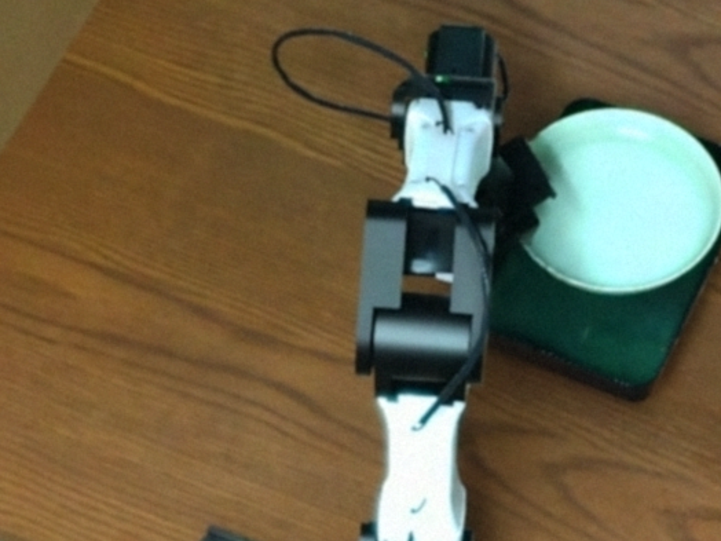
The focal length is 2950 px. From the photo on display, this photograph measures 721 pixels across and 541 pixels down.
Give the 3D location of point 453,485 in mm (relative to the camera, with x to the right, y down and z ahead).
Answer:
(70, 161, 2211)

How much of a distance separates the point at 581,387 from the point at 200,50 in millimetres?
504

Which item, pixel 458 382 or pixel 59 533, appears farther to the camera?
pixel 59 533

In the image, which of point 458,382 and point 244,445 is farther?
point 244,445

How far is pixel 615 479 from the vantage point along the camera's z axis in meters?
2.490

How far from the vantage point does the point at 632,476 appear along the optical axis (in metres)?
2.491

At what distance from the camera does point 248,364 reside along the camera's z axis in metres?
2.563

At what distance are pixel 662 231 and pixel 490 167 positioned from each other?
225 mm

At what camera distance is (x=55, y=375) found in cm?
256.1

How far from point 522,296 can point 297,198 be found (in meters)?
0.230

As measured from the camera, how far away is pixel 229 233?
103.92 inches

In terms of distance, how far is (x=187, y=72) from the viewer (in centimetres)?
274.1

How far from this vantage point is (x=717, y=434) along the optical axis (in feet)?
8.238

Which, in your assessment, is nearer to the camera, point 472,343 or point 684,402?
point 472,343

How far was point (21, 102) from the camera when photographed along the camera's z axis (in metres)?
2.700

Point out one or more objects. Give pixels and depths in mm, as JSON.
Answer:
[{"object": "pale green plate", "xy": [652, 183], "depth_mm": 2532}]

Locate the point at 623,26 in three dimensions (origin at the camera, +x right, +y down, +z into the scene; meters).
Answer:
(0.247, -0.228, 2.759)

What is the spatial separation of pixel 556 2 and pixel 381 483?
1.785 ft
